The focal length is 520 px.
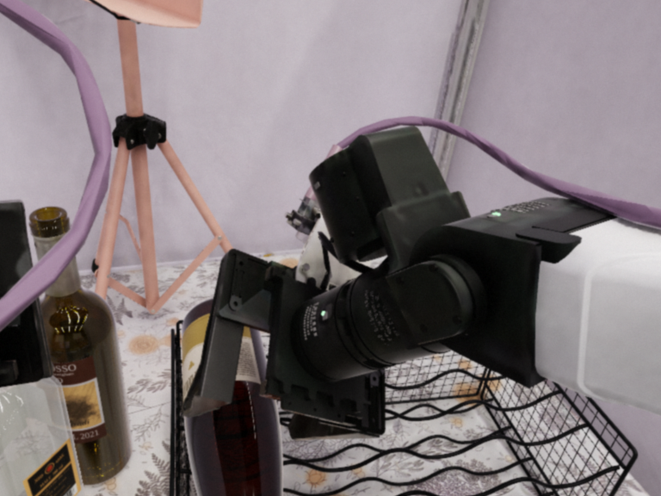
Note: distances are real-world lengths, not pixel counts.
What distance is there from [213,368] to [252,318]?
4.4 centimetres

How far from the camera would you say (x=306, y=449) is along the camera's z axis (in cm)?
57.8

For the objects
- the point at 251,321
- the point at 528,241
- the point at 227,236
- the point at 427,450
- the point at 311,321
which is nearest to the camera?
the point at 528,241

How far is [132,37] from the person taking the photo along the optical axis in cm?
52.3

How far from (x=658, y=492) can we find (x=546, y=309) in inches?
22.80

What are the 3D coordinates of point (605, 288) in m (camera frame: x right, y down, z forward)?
(0.087, 0.013, 0.173)

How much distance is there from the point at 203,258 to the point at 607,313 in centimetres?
56.9

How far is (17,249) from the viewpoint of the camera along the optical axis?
10.31 inches

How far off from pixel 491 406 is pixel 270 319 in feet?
0.88

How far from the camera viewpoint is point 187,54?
2.328 ft

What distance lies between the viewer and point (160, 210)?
81.7cm

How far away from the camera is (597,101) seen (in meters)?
0.64

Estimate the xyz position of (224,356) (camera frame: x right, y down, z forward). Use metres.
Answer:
(-0.068, 0.070, 0.328)

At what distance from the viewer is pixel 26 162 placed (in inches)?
27.84

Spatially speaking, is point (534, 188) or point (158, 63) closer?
point (158, 63)

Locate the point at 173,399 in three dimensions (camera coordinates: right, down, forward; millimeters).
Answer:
(-131, 126, 425)

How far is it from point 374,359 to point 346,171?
0.11 metres

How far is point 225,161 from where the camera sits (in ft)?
2.67

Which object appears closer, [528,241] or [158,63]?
[528,241]

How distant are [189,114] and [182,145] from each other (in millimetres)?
48

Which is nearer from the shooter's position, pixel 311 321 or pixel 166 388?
pixel 311 321

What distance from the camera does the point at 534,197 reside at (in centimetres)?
75.6

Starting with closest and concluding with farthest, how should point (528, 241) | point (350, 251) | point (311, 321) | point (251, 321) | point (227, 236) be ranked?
point (528, 241)
point (350, 251)
point (311, 321)
point (251, 321)
point (227, 236)
